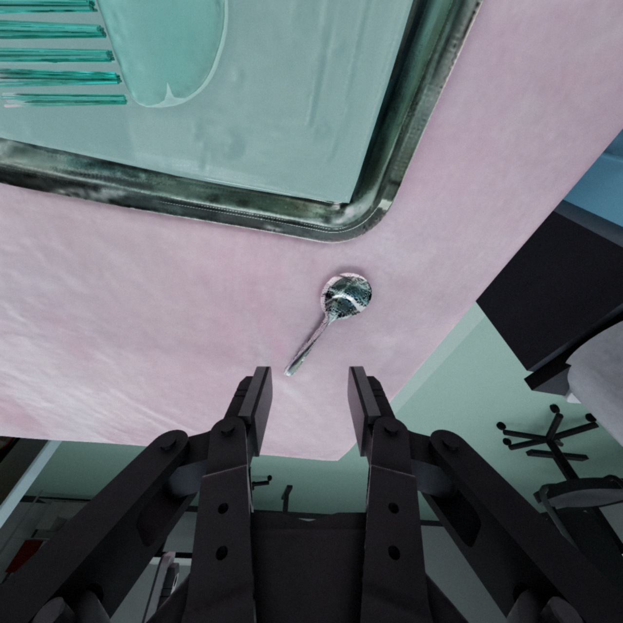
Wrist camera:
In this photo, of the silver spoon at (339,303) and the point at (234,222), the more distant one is the silver spoon at (339,303).
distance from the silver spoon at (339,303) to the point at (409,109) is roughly 0.137 metres
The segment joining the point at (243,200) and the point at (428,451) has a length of 0.159 metres.
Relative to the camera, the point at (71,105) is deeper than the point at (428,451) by 0.037 metres.
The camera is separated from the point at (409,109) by 0.119 metres.
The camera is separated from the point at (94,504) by 0.066 metres.
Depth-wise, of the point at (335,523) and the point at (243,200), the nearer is the point at (335,523).
